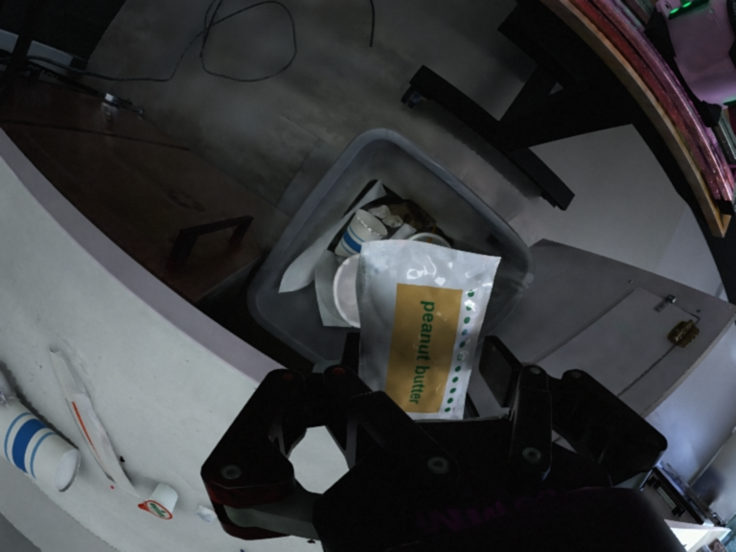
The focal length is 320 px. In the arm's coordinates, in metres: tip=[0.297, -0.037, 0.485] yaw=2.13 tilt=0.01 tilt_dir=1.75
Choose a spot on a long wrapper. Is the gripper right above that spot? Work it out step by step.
Long wrapper: pixel (80, 404)
Spot straight below the gripper: (375, 233)
Offset right in the image ≈ -0.304 m
Offset up in the image ≈ -0.112 m
Image right, in the arm's axes = (cos(yaw), sin(yaw)) = (cos(2.13), sin(2.13)) = (-0.531, 0.848)
Image up, in the arm's axes = (-sin(yaw), cos(yaw)) = (-0.848, -0.531)
Move = offset right * image right + offset up * image up = -0.304 * (-0.531, 0.848) + (-0.112) * (-0.848, -0.531) = (0.256, -0.198) m
Target = tip + move = (0.297, -0.037) + (0.256, -0.198) = (0.553, -0.235) m
Length of the move = sqrt(0.256^2 + (-0.198)^2) = 0.324 m
Lined up (within 0.02 m)? 0.324 >= 0.02, so no
